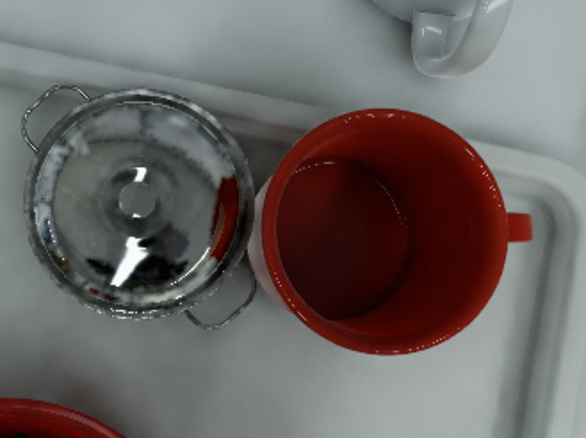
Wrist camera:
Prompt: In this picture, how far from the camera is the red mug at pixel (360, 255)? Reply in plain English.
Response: Somewhere near 343 mm.

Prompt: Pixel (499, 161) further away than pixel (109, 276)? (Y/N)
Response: Y.

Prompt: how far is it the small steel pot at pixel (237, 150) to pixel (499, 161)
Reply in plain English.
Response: My estimate is 120 mm.

